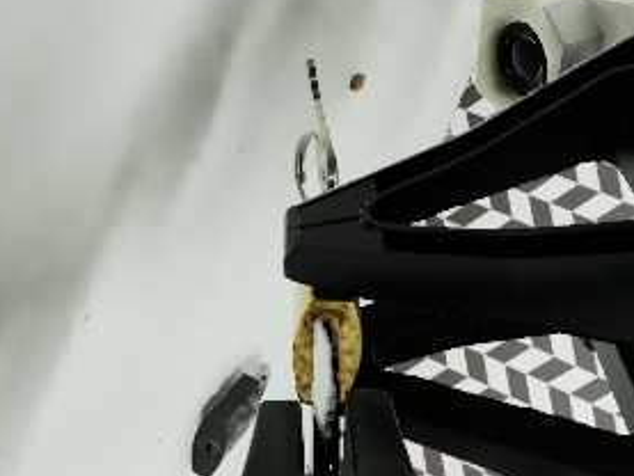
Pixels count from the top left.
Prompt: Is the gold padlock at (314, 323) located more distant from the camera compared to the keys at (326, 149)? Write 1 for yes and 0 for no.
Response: 0

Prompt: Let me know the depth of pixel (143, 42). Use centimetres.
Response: 13.7 cm.

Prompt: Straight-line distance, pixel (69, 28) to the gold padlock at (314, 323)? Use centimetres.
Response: 6.1 cm.

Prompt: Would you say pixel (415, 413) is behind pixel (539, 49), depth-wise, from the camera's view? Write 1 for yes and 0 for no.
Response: 0

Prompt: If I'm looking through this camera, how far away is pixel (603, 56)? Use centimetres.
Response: 12.7 cm.

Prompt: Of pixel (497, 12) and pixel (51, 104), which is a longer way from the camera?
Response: Pixel (497, 12).

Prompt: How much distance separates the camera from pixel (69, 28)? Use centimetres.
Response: 11.5 cm.

